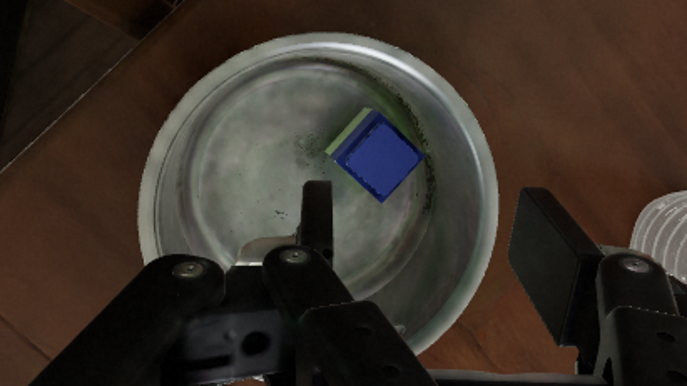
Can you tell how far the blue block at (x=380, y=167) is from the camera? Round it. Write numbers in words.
Thirty-two centimetres

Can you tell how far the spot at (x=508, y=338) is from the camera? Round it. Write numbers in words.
Forty centimetres

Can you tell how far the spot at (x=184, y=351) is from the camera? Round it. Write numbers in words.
Eleven centimetres

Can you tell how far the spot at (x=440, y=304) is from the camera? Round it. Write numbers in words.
Thirty-one centimetres

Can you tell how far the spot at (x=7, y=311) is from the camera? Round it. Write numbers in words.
Thirty-five centimetres

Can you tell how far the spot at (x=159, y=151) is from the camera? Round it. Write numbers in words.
Twenty-seven centimetres

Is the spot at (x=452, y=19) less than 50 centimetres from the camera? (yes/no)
Yes

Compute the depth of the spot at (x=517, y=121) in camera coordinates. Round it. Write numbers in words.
Thirty-seven centimetres

